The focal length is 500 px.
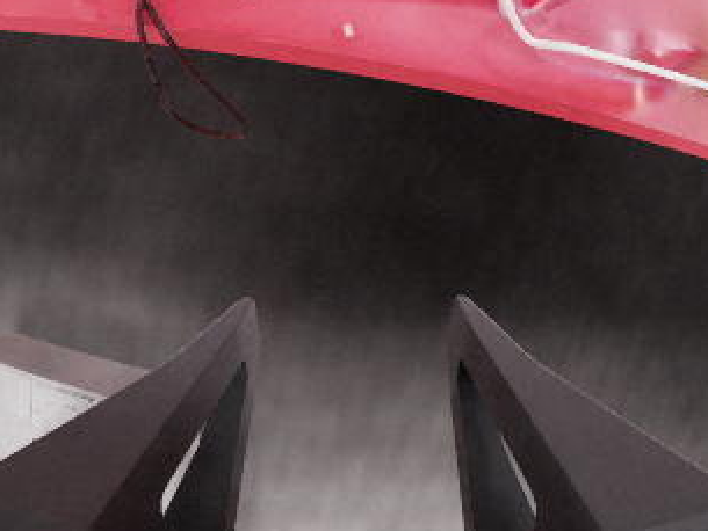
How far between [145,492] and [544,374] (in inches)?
2.39

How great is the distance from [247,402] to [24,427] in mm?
867

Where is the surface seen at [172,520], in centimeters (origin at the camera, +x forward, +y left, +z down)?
(9.1, 3.7, 5.4)

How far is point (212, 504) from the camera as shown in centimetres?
9.3

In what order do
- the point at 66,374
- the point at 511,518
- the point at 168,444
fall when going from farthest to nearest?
the point at 66,374
the point at 511,518
the point at 168,444

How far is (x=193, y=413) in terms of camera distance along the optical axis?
0.08 metres

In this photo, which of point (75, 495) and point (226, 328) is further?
point (226, 328)

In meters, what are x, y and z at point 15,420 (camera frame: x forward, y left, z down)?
(0.718, 0.589, 0.293)

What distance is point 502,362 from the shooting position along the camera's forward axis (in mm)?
79

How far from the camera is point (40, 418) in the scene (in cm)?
72.3

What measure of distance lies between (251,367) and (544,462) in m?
0.07

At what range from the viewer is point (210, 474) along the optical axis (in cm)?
9.7

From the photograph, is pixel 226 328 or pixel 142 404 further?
pixel 226 328

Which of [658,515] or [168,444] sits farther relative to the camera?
[168,444]

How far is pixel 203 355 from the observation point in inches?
3.35

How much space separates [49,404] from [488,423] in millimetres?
852

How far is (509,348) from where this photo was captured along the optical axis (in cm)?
8.4

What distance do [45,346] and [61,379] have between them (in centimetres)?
17.5

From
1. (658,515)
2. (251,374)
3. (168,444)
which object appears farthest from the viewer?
(251,374)

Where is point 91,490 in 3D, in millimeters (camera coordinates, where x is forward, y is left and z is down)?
(49, 30, 27)

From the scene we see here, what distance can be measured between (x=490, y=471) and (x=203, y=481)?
0.06 m

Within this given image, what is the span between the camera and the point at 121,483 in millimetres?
52

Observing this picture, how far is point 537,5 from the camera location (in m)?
0.26
